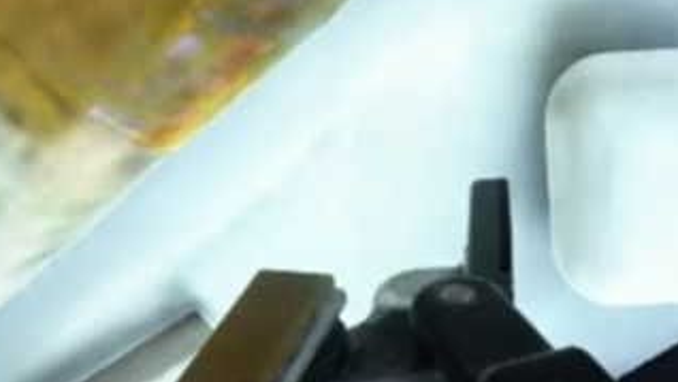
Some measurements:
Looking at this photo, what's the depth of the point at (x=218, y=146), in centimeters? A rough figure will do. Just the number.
22
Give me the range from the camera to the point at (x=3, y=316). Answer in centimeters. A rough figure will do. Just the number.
25
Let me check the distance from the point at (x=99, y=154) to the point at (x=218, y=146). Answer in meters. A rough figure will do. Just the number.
0.06
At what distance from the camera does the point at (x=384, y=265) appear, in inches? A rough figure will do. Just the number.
9
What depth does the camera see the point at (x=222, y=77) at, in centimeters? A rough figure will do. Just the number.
15
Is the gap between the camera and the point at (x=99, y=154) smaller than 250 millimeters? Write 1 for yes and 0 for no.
1
